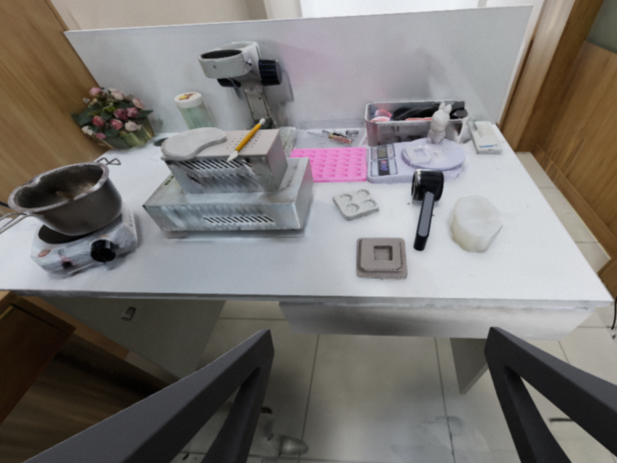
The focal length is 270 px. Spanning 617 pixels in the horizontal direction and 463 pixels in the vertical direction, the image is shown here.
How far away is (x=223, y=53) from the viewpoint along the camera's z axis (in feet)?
2.136

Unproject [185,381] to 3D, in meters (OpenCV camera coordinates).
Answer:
(-0.030, 0.040, 0.076)

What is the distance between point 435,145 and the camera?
594mm

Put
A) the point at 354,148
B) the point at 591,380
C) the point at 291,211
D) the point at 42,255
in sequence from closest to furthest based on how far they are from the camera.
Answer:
the point at 591,380, the point at 291,211, the point at 42,255, the point at 354,148

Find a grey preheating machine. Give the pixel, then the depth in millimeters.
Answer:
[273,178], 461 millimeters

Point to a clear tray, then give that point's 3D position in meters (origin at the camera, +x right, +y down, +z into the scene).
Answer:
[319,142], at (0.050, -0.222, 0.708)

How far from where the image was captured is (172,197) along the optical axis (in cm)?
51.9

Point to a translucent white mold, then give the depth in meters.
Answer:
[476, 236], 0.372 meters

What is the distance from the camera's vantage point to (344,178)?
0.600 meters

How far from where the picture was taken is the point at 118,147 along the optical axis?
0.910m

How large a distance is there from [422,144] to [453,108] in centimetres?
12.1

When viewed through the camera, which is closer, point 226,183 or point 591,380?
point 591,380

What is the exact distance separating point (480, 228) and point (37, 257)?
0.684 metres

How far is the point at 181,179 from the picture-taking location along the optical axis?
0.498 metres

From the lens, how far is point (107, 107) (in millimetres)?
842

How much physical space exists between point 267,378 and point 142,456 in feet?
0.196

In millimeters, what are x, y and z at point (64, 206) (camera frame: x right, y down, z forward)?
(-326, -30, 467)

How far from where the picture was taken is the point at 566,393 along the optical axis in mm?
52

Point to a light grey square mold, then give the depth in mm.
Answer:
[346, 205], 522 mm

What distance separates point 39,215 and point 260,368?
500 mm

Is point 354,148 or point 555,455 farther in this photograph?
point 354,148

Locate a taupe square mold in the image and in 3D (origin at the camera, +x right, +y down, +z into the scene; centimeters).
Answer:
(385,257), at (13.4, 4.1, 41.1)

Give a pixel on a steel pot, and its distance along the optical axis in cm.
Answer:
(82, 177), 55.7 cm
